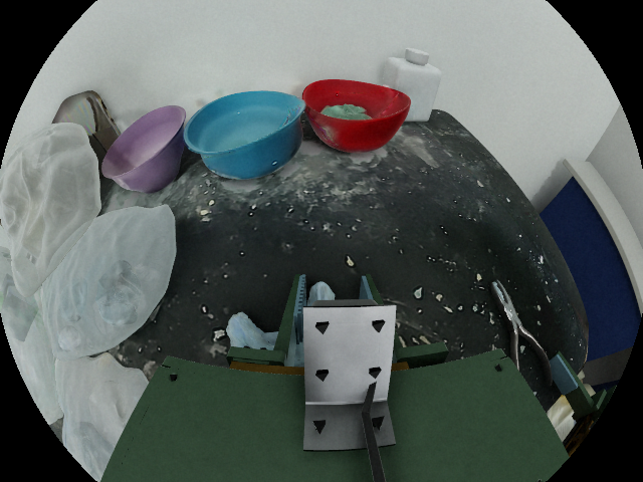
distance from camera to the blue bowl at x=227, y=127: 24.7 cm
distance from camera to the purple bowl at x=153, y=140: 24.1 cm
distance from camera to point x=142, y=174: 19.4 cm
